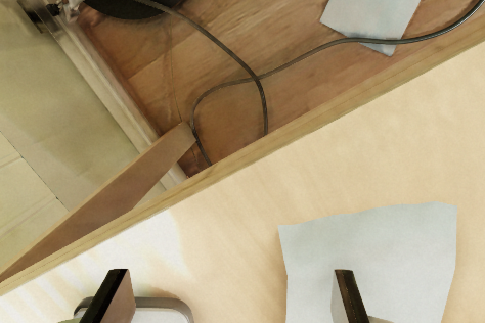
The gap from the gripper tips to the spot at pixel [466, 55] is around 5 inches.
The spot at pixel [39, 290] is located 5 inches from the end effector's fingertips.
